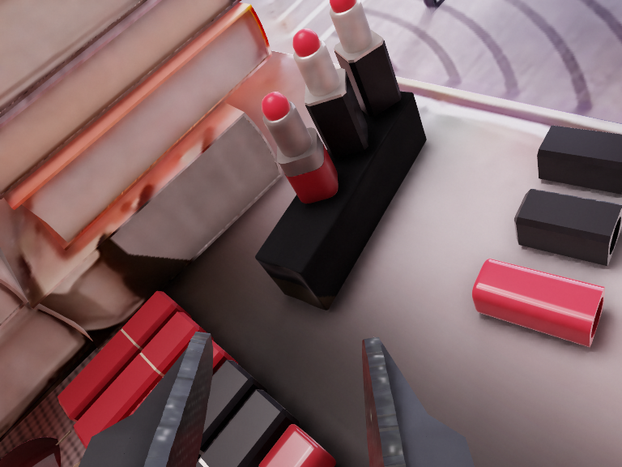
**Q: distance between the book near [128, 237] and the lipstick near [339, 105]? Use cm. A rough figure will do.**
14 cm

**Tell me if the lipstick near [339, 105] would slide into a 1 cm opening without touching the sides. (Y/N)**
N

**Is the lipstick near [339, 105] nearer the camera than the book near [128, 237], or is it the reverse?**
The lipstick

